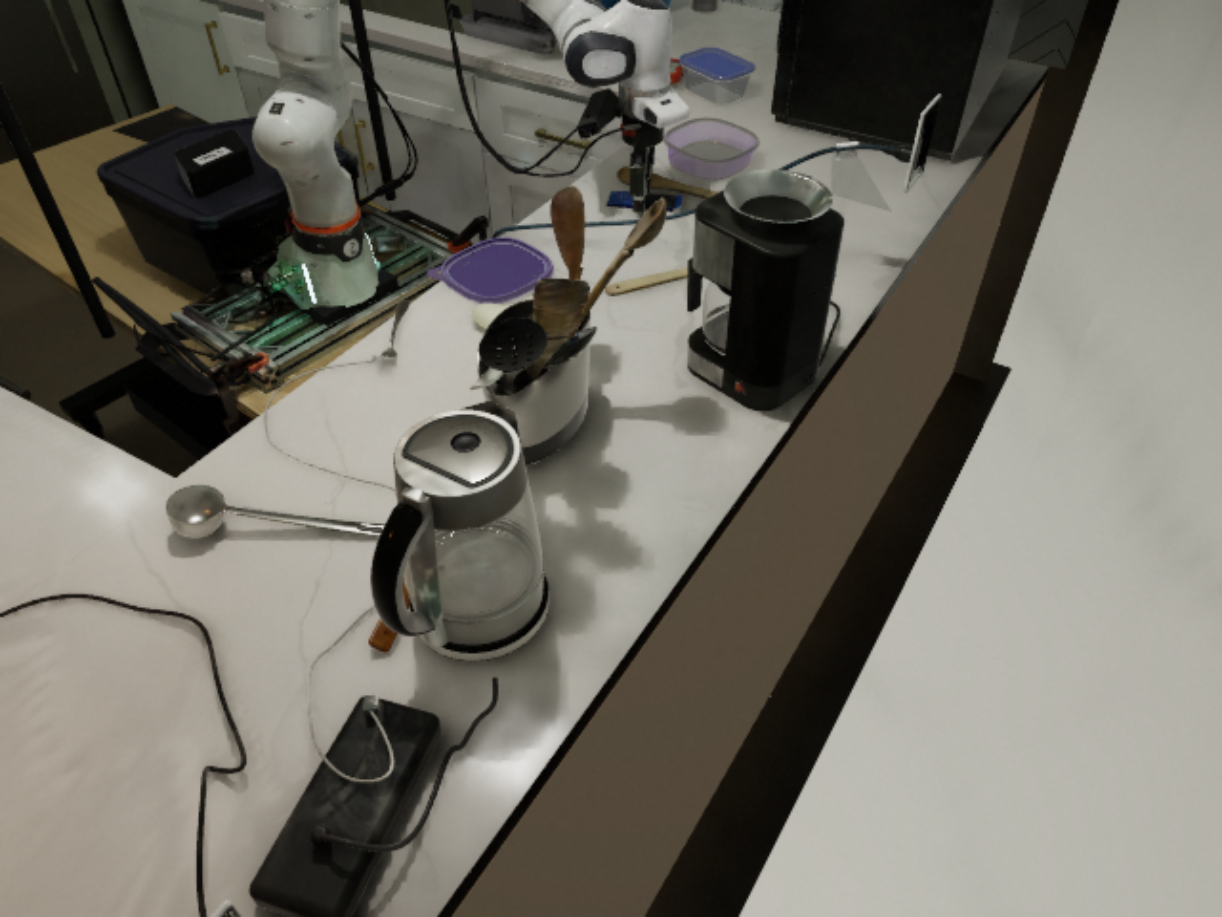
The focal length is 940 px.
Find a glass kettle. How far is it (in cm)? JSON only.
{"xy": [480, 503], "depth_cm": 87.3}
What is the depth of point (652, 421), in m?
1.290
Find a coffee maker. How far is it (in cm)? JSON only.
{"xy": [755, 276], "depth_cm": 116.6}
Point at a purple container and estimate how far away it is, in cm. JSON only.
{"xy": [734, 151], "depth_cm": 186.7}
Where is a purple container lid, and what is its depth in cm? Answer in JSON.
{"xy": [505, 260], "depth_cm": 158.0}
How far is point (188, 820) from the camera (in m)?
0.886
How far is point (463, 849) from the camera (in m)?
0.865
